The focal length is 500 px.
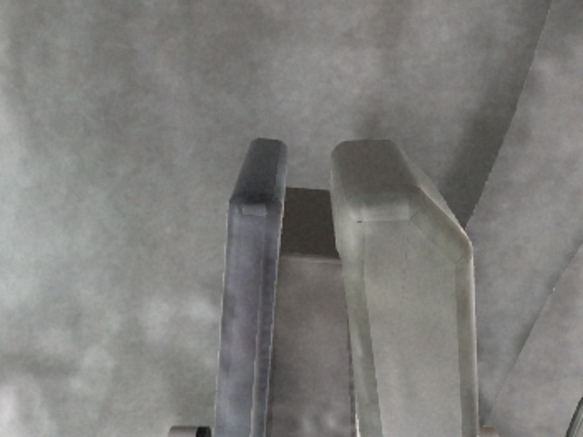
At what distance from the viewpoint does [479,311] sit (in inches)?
4.03

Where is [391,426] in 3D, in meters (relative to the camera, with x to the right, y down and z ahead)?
(0.016, 0.030, 0.083)

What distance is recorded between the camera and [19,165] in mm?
115

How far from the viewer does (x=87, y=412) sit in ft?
0.45

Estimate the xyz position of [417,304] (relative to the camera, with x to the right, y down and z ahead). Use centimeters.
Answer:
(1.8, 1.1, 7.3)

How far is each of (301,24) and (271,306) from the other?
0.186 feet

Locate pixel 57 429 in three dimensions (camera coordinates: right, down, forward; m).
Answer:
(-0.059, 0.051, 0.140)

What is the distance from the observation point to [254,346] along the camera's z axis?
0.249ft

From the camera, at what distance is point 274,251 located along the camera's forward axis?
0.07m

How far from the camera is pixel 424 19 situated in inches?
3.77

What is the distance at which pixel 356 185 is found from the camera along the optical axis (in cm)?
6.9

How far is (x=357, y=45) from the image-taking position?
9.9 cm

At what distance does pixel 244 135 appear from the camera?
0.11m

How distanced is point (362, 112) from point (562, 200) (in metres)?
0.04

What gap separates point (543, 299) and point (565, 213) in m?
0.02
